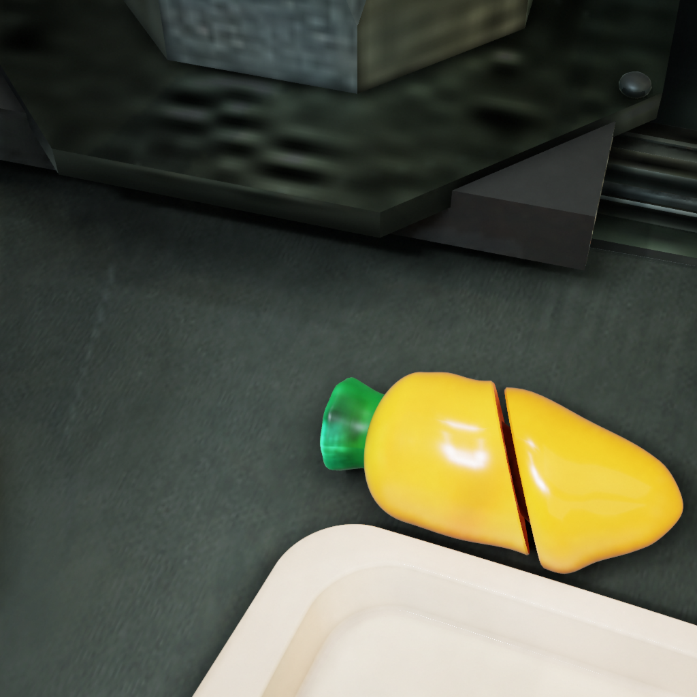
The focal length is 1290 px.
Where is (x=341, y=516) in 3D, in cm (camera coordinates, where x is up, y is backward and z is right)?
(-3.9, -29.9, -0.2)

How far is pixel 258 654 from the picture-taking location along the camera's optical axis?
264 millimetres

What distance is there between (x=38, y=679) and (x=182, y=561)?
4.0cm

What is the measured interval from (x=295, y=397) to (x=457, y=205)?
0.062 meters

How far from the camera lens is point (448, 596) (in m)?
0.276

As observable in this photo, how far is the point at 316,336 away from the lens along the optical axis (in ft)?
1.091

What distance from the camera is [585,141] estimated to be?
0.325 meters

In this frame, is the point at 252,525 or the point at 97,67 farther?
the point at 97,67

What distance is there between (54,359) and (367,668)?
0.117 meters

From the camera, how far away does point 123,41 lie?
345 millimetres

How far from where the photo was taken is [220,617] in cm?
28.4

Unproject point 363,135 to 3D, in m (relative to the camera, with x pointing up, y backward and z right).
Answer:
(0.053, -0.323, 0.004)

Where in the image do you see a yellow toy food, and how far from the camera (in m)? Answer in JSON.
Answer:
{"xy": [439, 427], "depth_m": 0.272}

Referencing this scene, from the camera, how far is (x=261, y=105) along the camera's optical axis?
1.082 feet

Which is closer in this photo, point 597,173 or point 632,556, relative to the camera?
point 632,556

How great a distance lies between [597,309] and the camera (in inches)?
13.26

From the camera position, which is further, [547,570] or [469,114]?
[469,114]

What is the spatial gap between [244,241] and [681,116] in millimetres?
138
